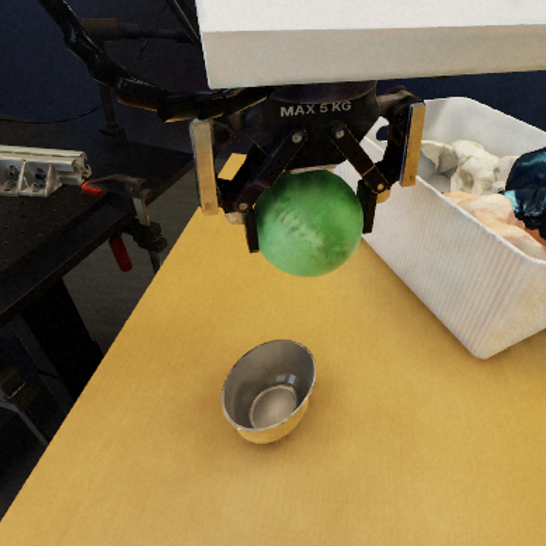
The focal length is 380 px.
Teleop here, how wide is the metal container seen at (268,375) so I can set the jaws?
A: 24 cm B: 9 cm C: 15 cm
Answer: B
